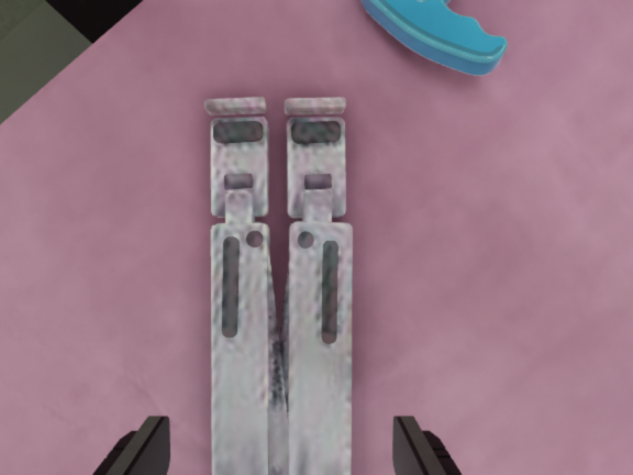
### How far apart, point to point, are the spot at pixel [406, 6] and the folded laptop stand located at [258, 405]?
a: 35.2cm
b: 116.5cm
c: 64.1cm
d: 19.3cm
d

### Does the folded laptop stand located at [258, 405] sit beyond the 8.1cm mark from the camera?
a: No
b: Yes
b

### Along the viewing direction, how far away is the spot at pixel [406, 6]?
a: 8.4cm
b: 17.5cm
b

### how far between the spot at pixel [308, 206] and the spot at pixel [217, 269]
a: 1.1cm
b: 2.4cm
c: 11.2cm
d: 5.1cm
d

